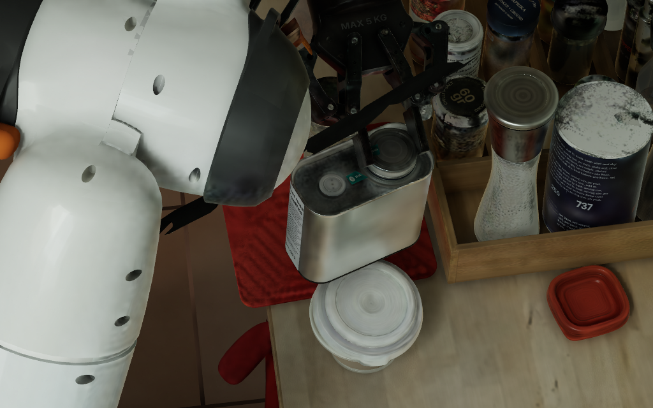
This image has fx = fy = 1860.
What is the distance between the camera and the spot at pixel (372, 260)? Answer in m.
1.57m
In this picture, how far from the camera is the coffee tin seen at (350, 230)? Answer in m.
1.50m
Estimate the distance between the camera and the small red lid seen at (601, 296). Answer in m.
1.67m
Tell me how far into the scene the dark purple tin seen at (615, 190) sits, measured from the camera. Answer in m.
1.62m
